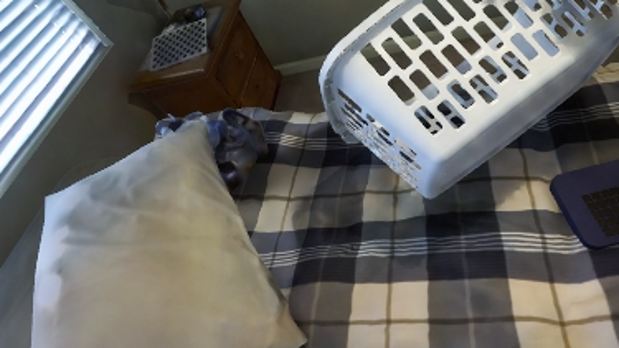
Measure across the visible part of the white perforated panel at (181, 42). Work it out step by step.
True size ≈ 29.1 cm
Edges: (151, 54), (206, 34)
Size in the image = √((206 - 151)² + (54 - 34)²) = 59 px
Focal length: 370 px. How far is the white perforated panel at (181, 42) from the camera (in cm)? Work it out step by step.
Distance = focal length · true size / size in the image = 370 · 29.1 / 59 = 182.5 cm
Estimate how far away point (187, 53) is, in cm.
175.7
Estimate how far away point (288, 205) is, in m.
1.005
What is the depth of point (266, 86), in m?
2.259
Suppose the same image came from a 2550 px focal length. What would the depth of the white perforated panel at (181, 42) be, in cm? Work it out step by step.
Distance = focal length · true size / size in the image = 2550 · 29.1 / 59 = 1257.7 cm
